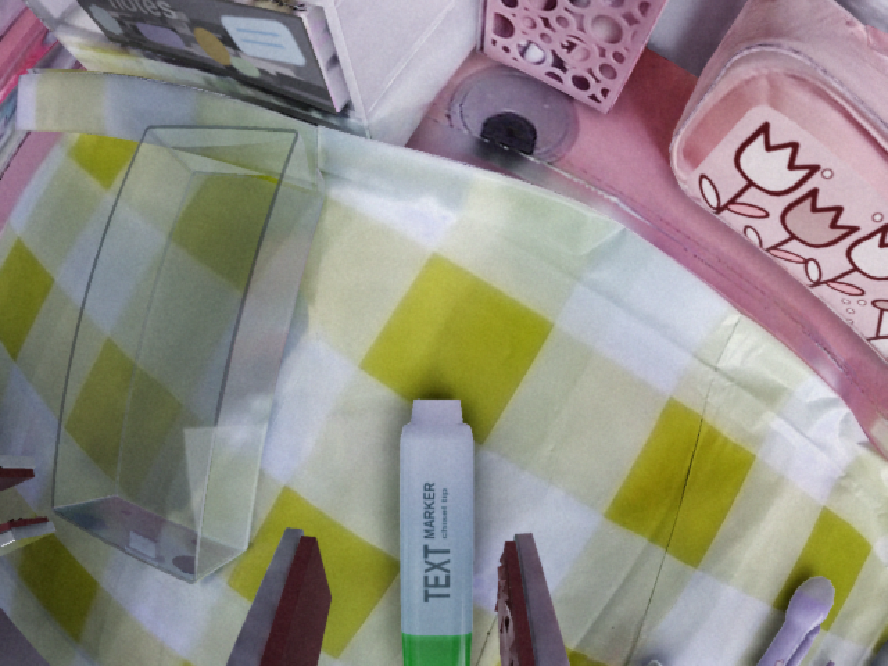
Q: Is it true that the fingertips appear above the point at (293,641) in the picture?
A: yes
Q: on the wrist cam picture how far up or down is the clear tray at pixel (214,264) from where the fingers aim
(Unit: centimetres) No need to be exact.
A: 4 up
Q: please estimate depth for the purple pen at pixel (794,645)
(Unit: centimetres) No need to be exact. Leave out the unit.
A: 13
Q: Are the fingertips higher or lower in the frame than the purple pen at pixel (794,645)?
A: higher
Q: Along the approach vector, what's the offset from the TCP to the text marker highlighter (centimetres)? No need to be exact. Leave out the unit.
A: 4
